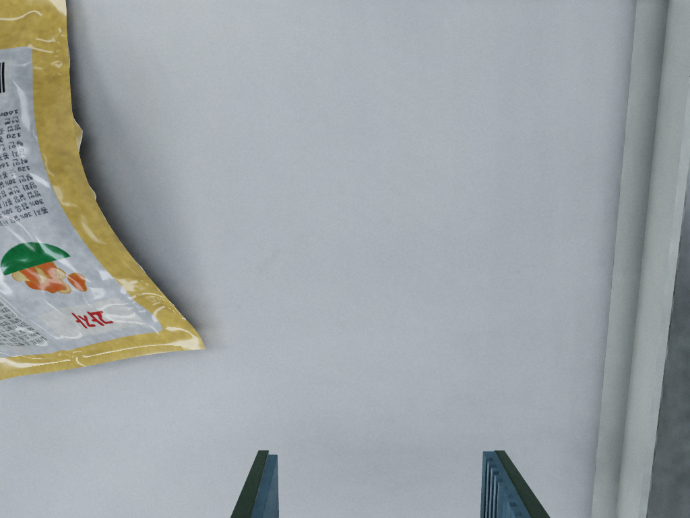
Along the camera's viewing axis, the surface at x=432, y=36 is 26.7 centimeters out.
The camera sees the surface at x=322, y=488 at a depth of 36.3 centimeters.
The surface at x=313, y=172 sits 30.4 centimeters from the camera.
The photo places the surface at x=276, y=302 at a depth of 33.4 centimeters.
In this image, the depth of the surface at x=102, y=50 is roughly 32.1 centimeters.
